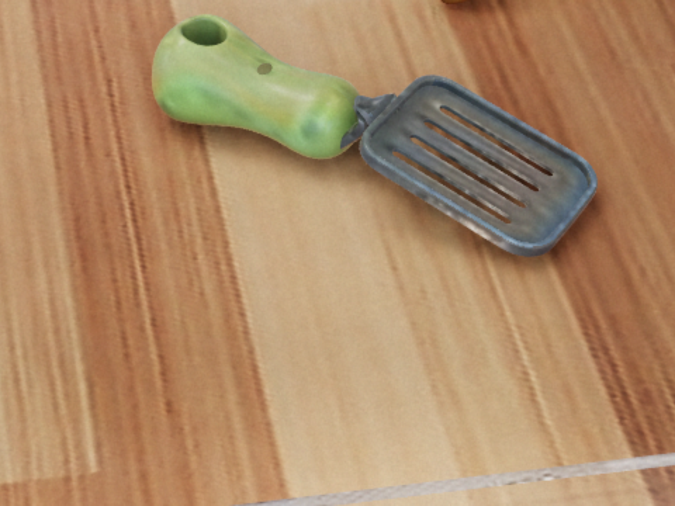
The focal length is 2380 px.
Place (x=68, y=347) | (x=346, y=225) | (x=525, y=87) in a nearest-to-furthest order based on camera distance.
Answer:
(x=68, y=347) → (x=346, y=225) → (x=525, y=87)

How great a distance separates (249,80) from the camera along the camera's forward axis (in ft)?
1.58

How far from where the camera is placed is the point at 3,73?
0.51m

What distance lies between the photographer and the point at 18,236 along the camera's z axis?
462 millimetres

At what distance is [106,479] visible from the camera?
1.335ft

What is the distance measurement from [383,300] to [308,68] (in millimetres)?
82

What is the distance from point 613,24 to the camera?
1.733 feet

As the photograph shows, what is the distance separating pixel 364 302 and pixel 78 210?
0.208 feet

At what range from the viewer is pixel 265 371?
431 millimetres

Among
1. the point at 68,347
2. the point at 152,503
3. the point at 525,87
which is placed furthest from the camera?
the point at 525,87

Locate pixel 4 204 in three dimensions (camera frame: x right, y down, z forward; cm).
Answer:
(-6.6, -1.0, 47.1)

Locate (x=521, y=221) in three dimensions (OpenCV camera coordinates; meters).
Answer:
(0.036, -0.006, 0.461)

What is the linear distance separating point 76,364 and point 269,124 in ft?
0.24

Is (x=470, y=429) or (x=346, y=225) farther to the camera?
(x=346, y=225)

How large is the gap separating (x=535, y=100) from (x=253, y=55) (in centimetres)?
6.2

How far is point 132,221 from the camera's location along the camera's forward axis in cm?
46.7

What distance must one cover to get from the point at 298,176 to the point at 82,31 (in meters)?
0.07

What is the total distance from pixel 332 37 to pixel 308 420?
128mm

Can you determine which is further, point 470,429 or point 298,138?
point 298,138

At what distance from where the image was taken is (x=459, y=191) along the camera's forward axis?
476 mm

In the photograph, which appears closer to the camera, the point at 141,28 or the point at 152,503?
the point at 152,503

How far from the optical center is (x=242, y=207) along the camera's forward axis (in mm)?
471

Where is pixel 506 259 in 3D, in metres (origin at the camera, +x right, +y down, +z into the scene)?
(0.033, 0.001, 0.459)
